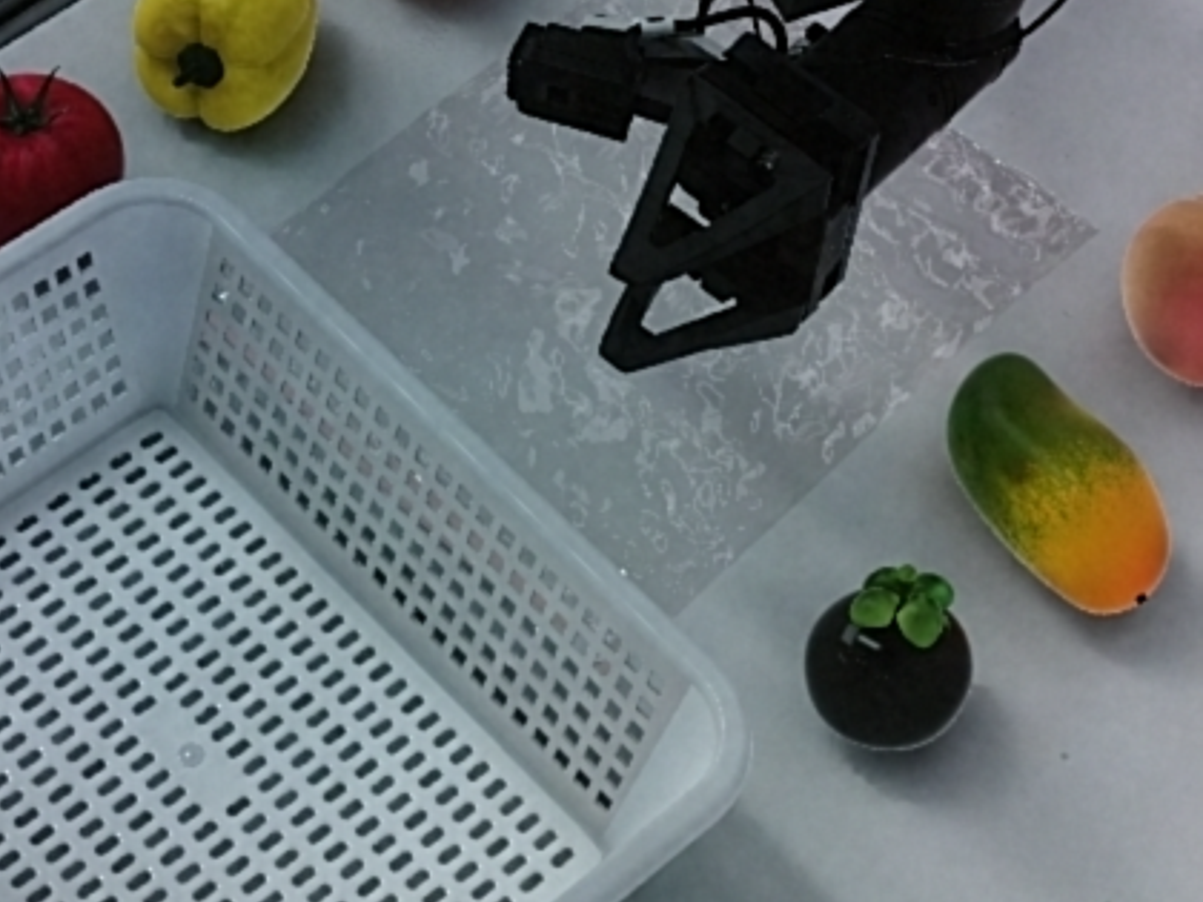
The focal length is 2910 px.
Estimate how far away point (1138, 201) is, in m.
1.298
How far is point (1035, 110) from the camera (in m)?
1.326
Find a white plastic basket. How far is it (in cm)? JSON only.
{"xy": [685, 743], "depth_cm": 103.6}
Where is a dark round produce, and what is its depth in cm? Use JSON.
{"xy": [903, 680], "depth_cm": 108.7}
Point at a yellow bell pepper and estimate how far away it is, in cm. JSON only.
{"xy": [219, 55], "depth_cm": 125.1}
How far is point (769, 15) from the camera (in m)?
1.093
